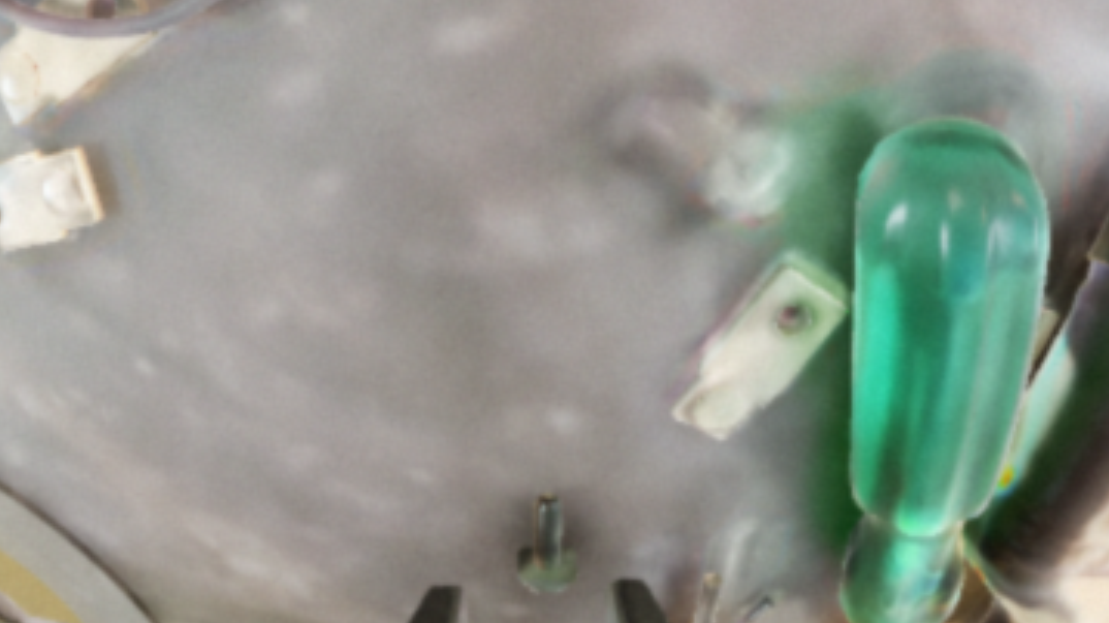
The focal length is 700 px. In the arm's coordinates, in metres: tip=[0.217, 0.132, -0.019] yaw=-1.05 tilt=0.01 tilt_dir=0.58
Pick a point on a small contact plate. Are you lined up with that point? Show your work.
Small contact plate: at (23, 72)
Spot straight below the gripper: (536, 585)
Error right in the picture: about -0.065 m
Error up in the picture: about 0.076 m
Picture right, in the arm's axes = (cos(yaw), sin(yaw)) = (cos(-1.05), sin(-1.05)) = (0.498, -0.867)
Picture up, in the arm's axes = (-sin(yaw), cos(yaw)) = (0.867, 0.498)
Move = error right * picture right + error up * picture up = -0.065 * (0.498, -0.867) + 0.076 * (0.867, 0.498) = (0.034, 0.094) m
Goal = tip + move = (0.217, 0.132) + (0.034, 0.094) = (0.251, 0.226) m
Length of the move = sqrt(0.034^2 + 0.094^2) = 0.100 m
Lined up (within 0.02 m)? 0.100 >= 0.02, so no
